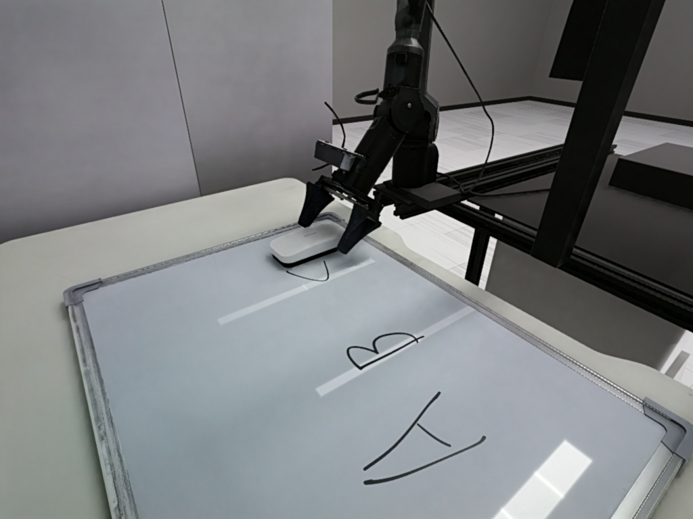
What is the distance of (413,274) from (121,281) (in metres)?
0.422

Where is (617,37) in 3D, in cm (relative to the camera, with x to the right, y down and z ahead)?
(33.7, -27.6, 47.2)

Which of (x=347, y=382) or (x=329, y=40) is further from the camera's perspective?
(x=329, y=40)

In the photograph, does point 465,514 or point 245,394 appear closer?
point 465,514

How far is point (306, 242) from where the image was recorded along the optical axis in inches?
23.01

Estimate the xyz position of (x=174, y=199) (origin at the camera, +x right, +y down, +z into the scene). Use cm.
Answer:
(-37.1, -13.0, 82.2)

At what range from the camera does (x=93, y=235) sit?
69.0cm

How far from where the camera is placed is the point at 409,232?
2324 millimetres

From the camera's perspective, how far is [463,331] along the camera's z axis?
460mm

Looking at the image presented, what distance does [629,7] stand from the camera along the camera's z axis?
1.489 feet

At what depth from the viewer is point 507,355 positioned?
1.402ft

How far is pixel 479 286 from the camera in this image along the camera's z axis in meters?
1.850

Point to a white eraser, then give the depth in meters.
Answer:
(302, 241), 0.587 meters

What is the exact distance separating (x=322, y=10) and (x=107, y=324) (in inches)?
30.21

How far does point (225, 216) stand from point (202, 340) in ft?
1.231

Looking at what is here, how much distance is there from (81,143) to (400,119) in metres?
0.570

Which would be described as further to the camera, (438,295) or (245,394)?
(438,295)

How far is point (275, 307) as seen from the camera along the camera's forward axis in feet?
1.624
